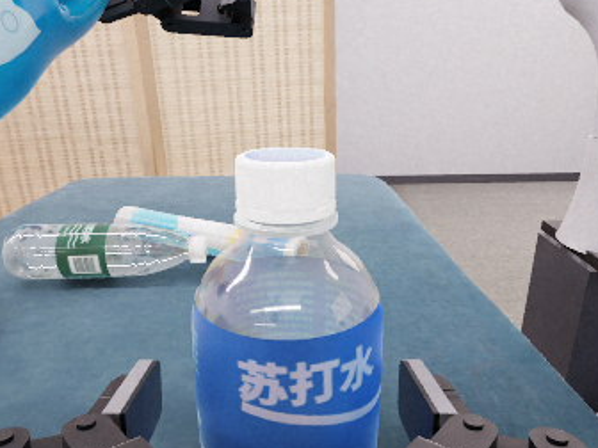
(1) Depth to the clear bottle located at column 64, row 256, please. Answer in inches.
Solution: 20.0 in
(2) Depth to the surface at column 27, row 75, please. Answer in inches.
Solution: 8.3 in
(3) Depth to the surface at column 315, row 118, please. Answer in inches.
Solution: 50.2 in
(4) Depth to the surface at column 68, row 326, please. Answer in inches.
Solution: 17.4 in
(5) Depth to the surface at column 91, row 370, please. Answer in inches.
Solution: 14.8 in
